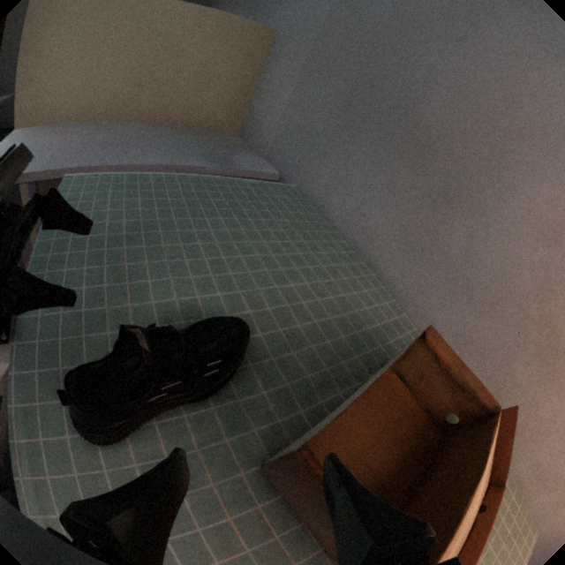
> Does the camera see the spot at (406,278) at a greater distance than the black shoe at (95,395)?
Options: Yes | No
Yes
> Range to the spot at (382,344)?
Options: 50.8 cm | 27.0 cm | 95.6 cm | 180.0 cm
50.8 cm
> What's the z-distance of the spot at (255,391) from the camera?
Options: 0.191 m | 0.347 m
0.347 m
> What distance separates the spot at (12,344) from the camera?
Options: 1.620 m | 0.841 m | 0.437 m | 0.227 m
0.227 m
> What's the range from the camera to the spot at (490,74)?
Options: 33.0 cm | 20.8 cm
33.0 cm
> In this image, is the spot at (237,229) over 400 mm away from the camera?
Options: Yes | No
Yes
